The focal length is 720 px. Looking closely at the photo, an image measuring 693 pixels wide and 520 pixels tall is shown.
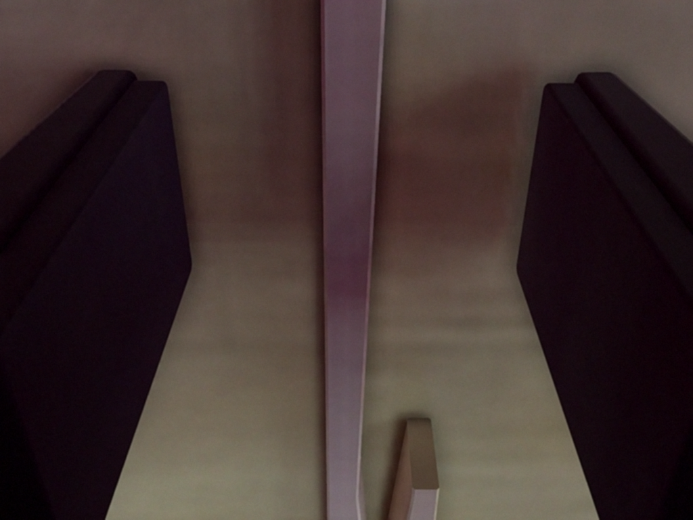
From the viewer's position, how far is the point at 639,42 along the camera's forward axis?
7.9 cm

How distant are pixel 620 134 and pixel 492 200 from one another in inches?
1.22

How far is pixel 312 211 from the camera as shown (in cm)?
9.0

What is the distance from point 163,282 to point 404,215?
1.31 inches

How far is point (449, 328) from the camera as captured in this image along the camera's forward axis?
3.94 inches

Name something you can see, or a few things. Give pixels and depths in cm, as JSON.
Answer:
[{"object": "wooden clamp", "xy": [354, 76], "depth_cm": 6.7}]

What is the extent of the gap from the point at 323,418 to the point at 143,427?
0.091ft

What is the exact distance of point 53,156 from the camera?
5.4 centimetres

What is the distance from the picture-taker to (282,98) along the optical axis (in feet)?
0.270

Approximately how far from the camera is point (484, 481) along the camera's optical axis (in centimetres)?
11.7

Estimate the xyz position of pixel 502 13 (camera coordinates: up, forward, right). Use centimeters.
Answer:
(2.6, 7.7, 1.7)

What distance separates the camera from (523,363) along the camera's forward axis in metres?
0.103

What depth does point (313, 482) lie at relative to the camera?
0.118m

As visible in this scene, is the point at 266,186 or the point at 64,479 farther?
the point at 266,186

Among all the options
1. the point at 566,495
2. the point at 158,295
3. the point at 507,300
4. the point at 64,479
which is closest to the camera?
the point at 64,479

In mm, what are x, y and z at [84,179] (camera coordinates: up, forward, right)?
(6, 52, -19)

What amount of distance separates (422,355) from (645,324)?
0.192 feet

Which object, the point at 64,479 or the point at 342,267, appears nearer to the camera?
the point at 64,479
